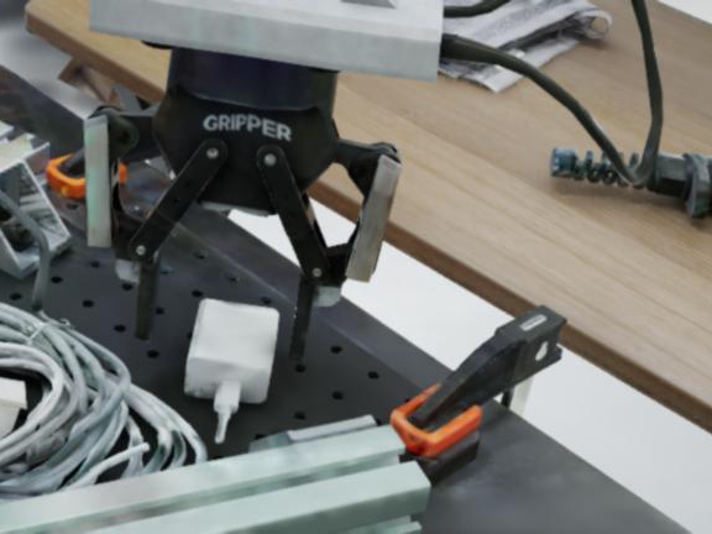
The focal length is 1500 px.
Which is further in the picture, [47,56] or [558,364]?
[47,56]

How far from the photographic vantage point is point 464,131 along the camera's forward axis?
993 millimetres

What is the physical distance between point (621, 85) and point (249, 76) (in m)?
0.518

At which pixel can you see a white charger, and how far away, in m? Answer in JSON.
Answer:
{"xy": [214, 365], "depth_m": 0.686}

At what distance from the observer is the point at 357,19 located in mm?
558

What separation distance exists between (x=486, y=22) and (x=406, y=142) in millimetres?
178

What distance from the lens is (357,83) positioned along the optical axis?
3.382 feet

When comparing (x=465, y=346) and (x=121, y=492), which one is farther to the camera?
(x=465, y=346)

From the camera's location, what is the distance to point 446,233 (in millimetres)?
882

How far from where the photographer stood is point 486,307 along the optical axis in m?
2.100

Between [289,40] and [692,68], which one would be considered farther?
[692,68]

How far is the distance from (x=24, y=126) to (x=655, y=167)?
388 mm

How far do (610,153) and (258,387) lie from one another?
0.669 ft

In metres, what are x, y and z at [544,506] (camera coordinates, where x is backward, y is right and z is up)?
(-0.686, 0.086, -0.109)

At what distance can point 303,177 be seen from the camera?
0.666 m

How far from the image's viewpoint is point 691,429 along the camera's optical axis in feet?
6.338

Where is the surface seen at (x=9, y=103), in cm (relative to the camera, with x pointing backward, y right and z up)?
(-92.7, -21.5, 10.2)

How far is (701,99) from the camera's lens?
108.6 cm
